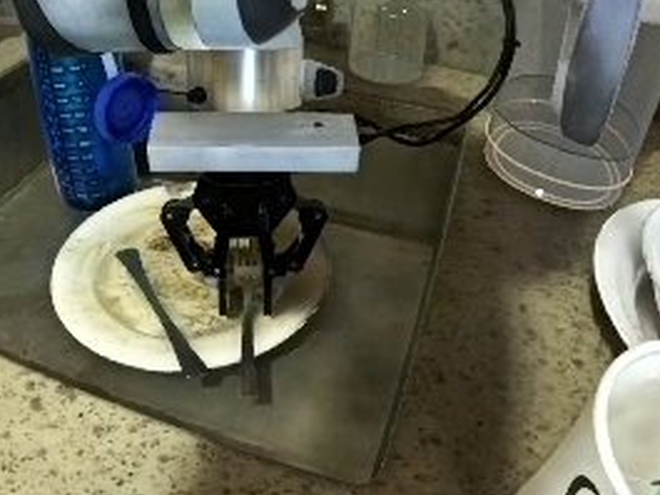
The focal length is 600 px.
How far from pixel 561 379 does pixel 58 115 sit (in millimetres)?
522

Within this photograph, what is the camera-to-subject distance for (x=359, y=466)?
0.438 meters

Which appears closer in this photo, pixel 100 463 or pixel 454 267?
pixel 100 463

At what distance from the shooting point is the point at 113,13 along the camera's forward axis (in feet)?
0.991

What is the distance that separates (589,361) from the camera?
32.3 centimetres

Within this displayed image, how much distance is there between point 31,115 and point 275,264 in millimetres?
428

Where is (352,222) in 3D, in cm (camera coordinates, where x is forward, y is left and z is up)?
(66.9, -2.5, 2.8)

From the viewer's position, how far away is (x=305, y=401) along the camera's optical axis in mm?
482

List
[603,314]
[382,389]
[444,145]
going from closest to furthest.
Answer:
[603,314] → [382,389] → [444,145]

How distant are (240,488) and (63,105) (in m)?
0.455

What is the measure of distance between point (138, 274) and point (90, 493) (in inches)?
13.29

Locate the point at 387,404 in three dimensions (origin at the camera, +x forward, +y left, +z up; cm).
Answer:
(48.5, -4.8, -13.1)

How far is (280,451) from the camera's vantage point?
17.46 inches

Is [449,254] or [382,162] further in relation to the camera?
[382,162]

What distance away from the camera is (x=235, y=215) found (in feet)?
1.549

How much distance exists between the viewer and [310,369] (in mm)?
509

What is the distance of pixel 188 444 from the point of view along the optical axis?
267 mm
